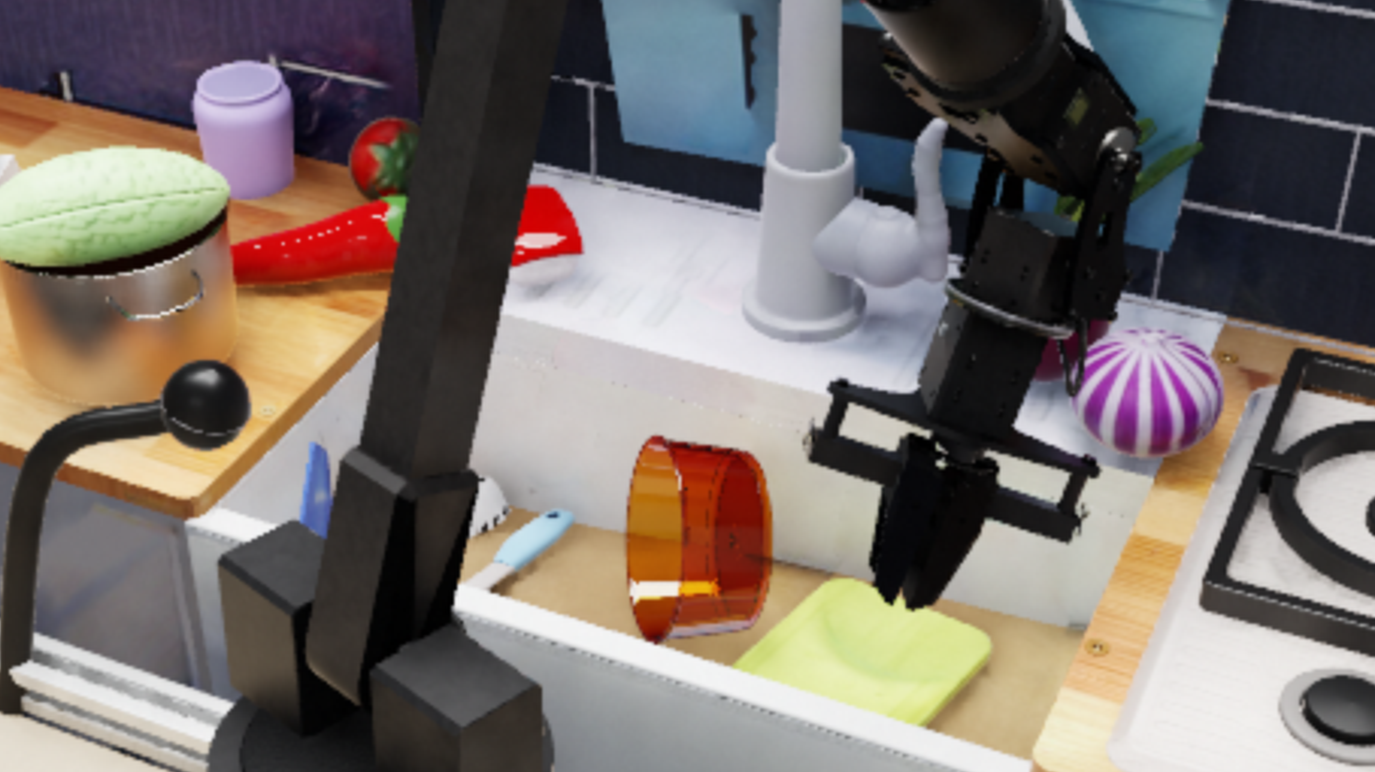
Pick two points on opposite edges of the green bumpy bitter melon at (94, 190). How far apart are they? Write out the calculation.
Actual size ≈ 4.4 cm
Edges: (87, 151), (107, 260)
Size in pixels = √((107 - 87)² + (260 - 151)²) = 111 px
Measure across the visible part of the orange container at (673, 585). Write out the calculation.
Actual size ≈ 7.6 cm
Edges: (699, 445), (699, 635)
Size in pixels = 635 - 445 = 190 px
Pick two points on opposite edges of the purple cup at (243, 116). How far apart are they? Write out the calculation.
Actual size ≈ 6.6 cm
Edges: (243, 61), (243, 199)
Size in pixels = 199 - 61 = 138 px
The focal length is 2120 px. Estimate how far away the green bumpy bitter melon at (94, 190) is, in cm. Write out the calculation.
Distance from the camera = focal length × actual size / size in pixels = 2120 × 4.4 / 111 = 84.0 cm
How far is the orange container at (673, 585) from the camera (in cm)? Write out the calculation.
Distance from the camera = focal length × actual size / size in pixels = 2120 × 7.6 / 190 = 84.8 cm
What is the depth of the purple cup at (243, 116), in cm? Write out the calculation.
Distance from the camera = focal length × actual size / size in pixels = 2120 × 6.6 / 138 = 101.4 cm
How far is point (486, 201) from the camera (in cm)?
50.6
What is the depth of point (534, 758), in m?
0.540
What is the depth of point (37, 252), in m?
0.831
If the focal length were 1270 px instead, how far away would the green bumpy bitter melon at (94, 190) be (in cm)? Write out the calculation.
Distance from the camera = focal length × actual size / size in pixels = 1270 × 4.4 / 111 = 50.3 cm
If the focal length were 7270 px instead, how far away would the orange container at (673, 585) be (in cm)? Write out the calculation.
Distance from the camera = focal length × actual size / size in pixels = 7270 × 7.6 / 190 = 290.8 cm
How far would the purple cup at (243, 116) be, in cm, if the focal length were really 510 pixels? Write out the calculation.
Distance from the camera = focal length × actual size / size in pixels = 510 × 6.6 / 138 = 24.4 cm
